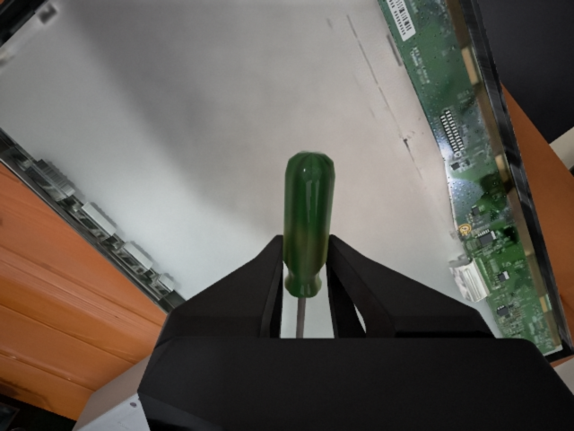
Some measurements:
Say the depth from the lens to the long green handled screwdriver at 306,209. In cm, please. 11.8
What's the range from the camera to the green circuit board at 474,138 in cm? 17.0
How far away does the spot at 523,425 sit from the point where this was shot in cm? 4.7
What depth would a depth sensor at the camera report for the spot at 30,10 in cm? 14.8
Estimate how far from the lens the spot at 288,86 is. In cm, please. 15.9
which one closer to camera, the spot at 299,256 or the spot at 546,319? spot at 299,256
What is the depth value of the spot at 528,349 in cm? 5.7
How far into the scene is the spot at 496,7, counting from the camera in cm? 34.6
